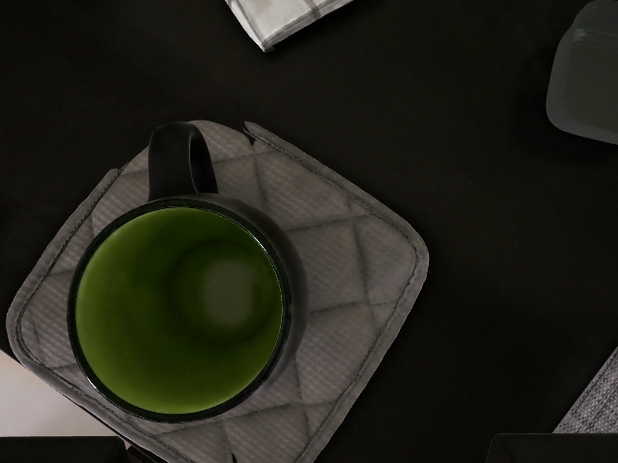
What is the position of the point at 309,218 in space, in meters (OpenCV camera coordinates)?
(0.000, -0.008, 0.302)

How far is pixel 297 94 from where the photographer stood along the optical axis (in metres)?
0.312

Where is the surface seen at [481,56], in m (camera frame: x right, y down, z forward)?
(0.114, -0.116, 0.319)

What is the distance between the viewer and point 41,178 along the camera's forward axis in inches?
11.93

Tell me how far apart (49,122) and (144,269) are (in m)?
0.121

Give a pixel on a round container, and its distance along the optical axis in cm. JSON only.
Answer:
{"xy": [169, 281], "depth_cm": 28.8}

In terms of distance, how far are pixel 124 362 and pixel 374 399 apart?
0.155 m

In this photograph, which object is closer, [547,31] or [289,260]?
[289,260]

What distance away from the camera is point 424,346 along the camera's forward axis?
30.6 cm

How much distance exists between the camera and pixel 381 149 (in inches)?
12.30

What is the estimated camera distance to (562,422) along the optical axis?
305 mm

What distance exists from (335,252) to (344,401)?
9.2 cm

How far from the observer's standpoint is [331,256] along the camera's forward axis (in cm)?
29.9

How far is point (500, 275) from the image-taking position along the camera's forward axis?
12.24 inches

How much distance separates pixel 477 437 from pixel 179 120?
278 millimetres

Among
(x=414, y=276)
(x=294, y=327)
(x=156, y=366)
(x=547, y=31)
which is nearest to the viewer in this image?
(x=294, y=327)

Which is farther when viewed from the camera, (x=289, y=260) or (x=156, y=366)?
(x=156, y=366)

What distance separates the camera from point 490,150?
31.5cm
